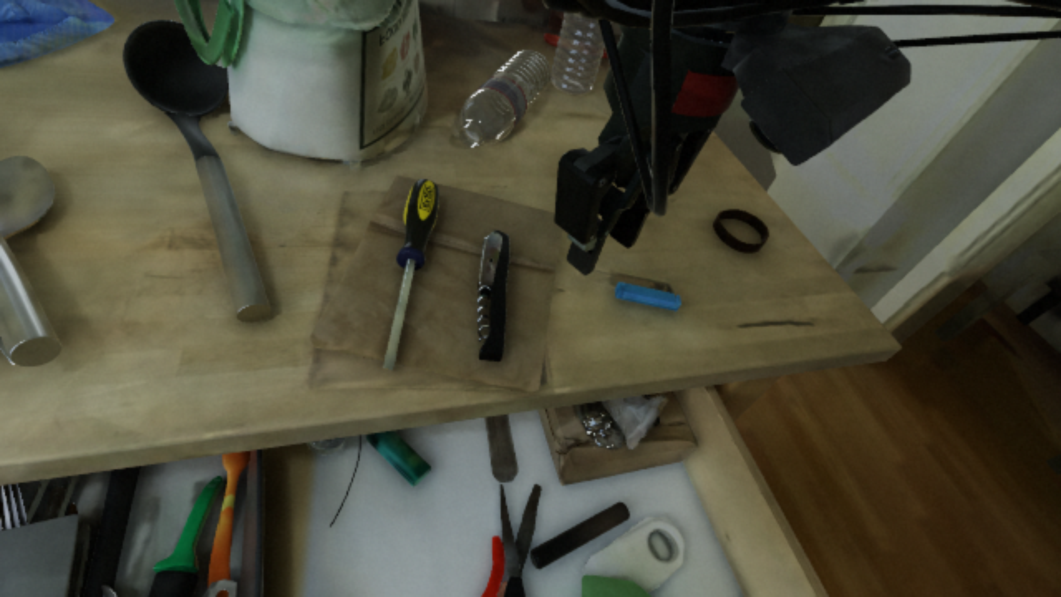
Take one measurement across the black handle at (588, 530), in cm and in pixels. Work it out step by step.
Real size ≈ 10.7 cm
Edges: (532, 561), (628, 508)
Size in the image = √((628 − 532)² + (561 − 508)²) = 110 px
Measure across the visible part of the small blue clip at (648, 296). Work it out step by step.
Real size ≈ 5.9 cm
Edges: (615, 289), (681, 303)
Size in the image = √((681 − 615)² + (303 − 289)²) = 67 px
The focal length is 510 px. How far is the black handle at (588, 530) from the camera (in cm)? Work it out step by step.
Distance from the camera = focal length × real size ÷ size in the image = 510 × 10.7 ÷ 110 = 49.6 cm
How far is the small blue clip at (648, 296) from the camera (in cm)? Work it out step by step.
Distance from the camera = focal length × real size ÷ size in the image = 510 × 5.9 ÷ 67 = 44.9 cm
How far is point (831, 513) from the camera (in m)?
1.35
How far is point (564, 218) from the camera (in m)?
0.32
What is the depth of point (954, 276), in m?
1.42
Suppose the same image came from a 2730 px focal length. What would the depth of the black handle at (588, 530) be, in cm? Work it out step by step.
Distance from the camera = focal length × real size ÷ size in the image = 2730 × 10.7 ÷ 110 = 265.6 cm
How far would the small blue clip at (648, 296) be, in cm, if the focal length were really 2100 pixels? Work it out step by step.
Distance from the camera = focal length × real size ÷ size in the image = 2100 × 5.9 ÷ 67 = 184.9 cm
